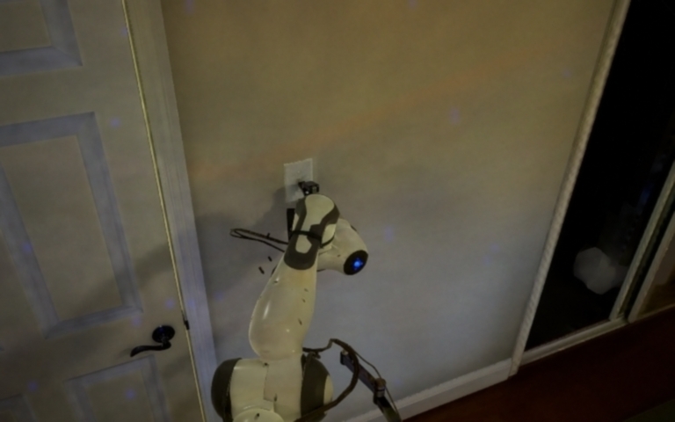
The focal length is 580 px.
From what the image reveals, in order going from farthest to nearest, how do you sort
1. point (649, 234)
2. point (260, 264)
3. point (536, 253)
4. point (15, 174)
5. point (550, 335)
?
point (550, 335) → point (649, 234) → point (536, 253) → point (260, 264) → point (15, 174)

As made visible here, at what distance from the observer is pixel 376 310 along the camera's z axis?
2062mm

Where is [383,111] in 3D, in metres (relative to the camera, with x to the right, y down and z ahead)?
(0.126, -0.273, 1.600)

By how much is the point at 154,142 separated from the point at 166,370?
2.568 feet

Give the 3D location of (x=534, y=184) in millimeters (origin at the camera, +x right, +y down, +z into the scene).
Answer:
(690, -94, 2043)

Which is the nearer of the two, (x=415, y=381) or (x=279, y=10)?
(x=279, y=10)

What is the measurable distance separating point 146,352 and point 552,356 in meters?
1.969

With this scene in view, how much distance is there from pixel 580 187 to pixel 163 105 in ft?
5.743

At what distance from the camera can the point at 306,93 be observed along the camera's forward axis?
1.471 m

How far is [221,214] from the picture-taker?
1.564 m

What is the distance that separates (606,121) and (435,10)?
1.144 m

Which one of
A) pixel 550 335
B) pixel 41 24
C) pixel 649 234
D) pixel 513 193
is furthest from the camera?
pixel 550 335

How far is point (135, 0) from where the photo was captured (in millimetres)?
1180

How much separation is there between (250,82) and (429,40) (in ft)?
1.618

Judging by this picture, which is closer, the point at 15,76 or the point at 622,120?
the point at 15,76

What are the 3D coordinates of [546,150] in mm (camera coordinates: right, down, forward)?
(704, -203, 1971)

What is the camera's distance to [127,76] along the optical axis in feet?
4.140

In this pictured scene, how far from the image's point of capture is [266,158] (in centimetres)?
152.7

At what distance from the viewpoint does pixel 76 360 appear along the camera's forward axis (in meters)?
1.630

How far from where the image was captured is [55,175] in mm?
1318

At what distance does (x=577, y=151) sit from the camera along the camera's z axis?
2.024 m

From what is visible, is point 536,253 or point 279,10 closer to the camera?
point 279,10

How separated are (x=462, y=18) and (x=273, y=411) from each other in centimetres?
110.1
